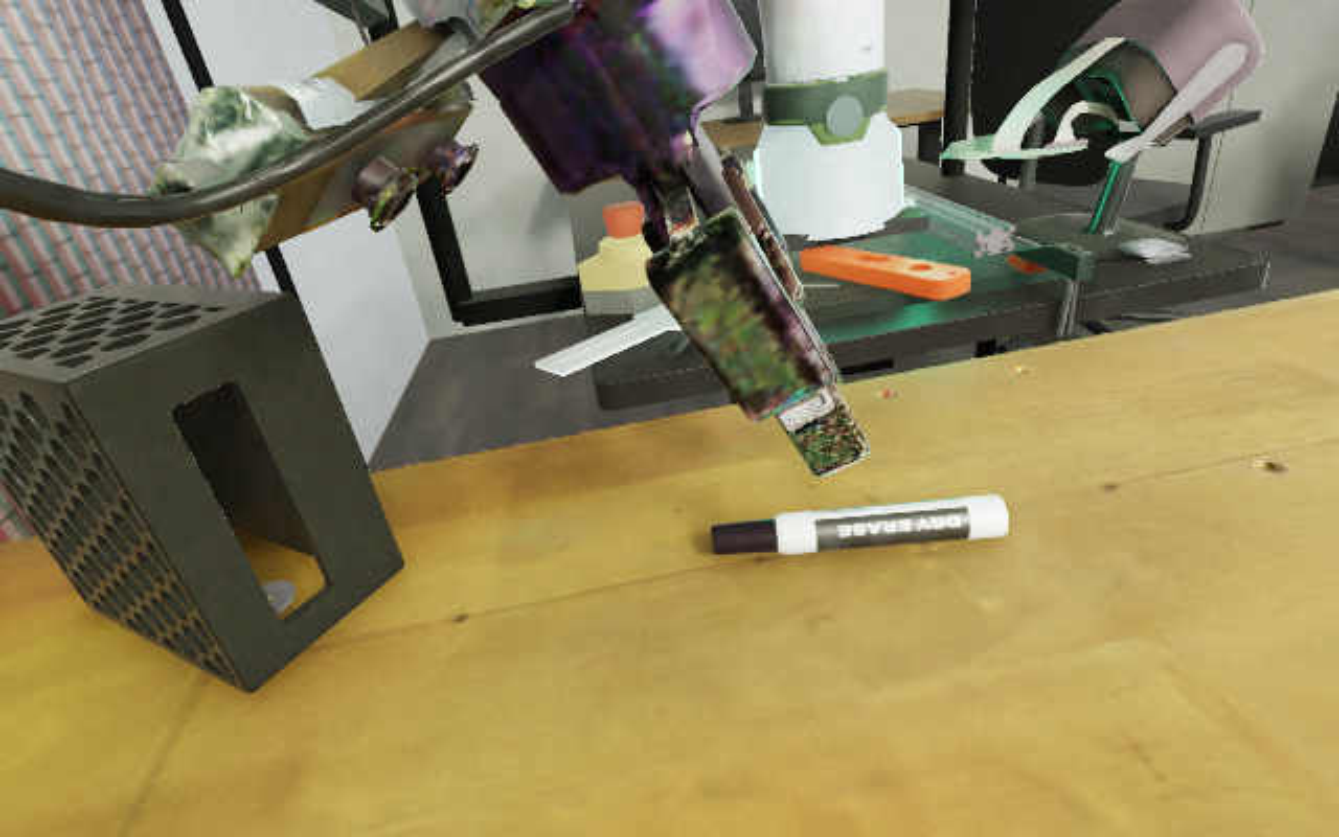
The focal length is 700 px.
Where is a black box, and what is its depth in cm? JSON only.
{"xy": [231, 427], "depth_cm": 31.9}
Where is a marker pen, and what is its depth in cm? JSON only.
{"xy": [825, 536], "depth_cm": 28.8}
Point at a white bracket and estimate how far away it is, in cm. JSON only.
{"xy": [593, 350], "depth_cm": 61.3}
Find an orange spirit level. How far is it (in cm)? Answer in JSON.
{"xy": [865, 270], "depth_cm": 63.5}
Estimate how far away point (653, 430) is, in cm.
41.2
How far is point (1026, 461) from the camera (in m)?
0.336
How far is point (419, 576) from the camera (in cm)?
32.1
